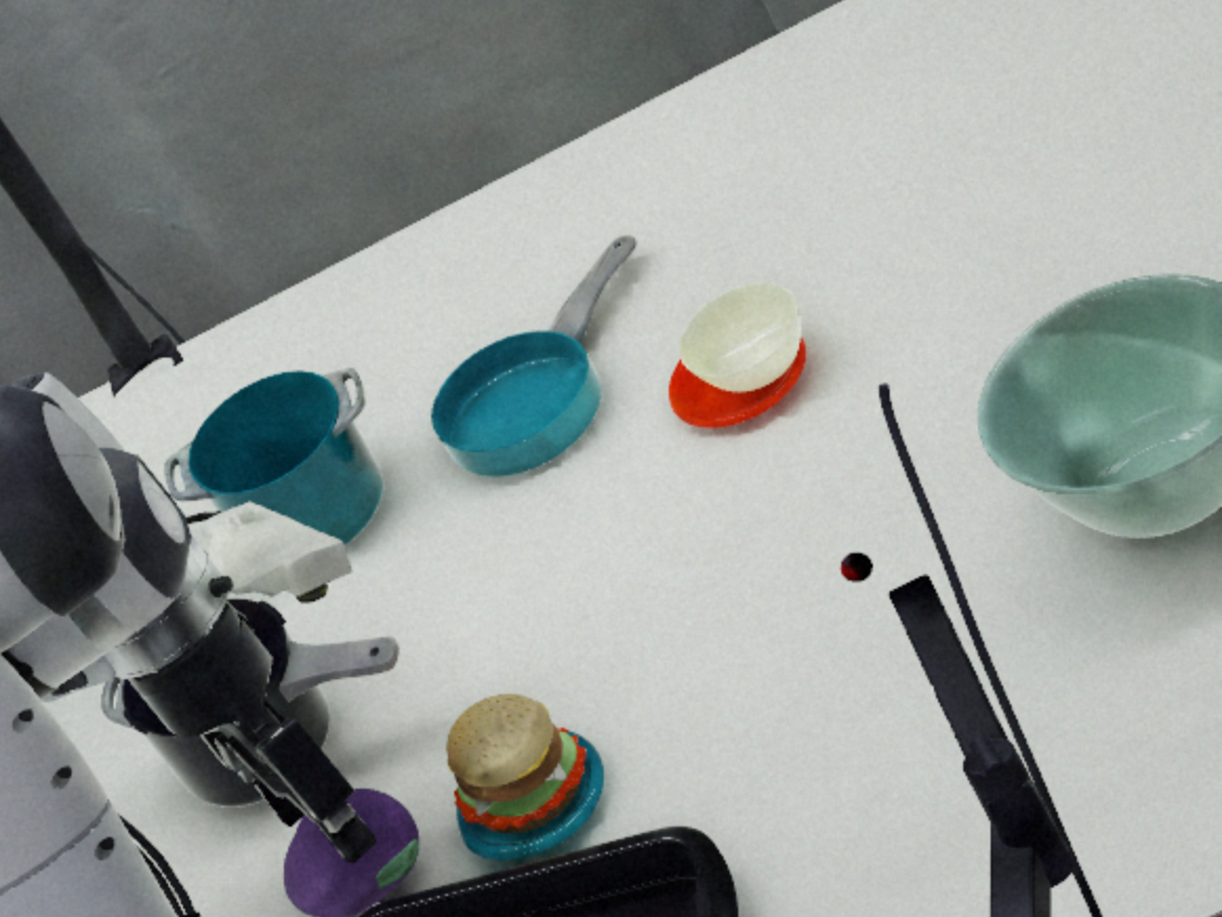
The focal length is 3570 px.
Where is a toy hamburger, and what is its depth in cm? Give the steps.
Position in the image: (486, 758)
Edges: (458, 716), (558, 815)
Apparent span = sqrt((558 - 458)**2 + (815 - 716)**2) = 141 px
Actual span ~ 8.3 cm
Depth = focal length * actual span / apparent span = 3570 * 8.3 / 141 = 210.1 cm
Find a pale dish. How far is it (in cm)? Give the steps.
Position in the image: (758, 331)
Edges: (702, 380), (790, 292)
Apparent span = sqrt((790 - 702)**2 + (380 - 292)**2) = 124 px
Actual span ~ 8.3 cm
Depth = focal length * actual span / apparent span = 3570 * 8.3 / 124 = 239.0 cm
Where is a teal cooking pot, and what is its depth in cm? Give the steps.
Position in the image: (293, 436)
Edges: (206, 419), (378, 464)
Apparent span = sqrt((378 - 206)**2 + (464 - 419)**2) = 178 px
Actual span ~ 12.2 cm
Depth = focal length * actual span / apparent span = 3570 * 12.2 / 178 = 244.7 cm
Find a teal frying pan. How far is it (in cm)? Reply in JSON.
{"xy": [480, 411], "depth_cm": 241.8}
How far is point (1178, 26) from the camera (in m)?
2.343
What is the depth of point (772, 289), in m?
2.291
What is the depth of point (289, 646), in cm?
222.7
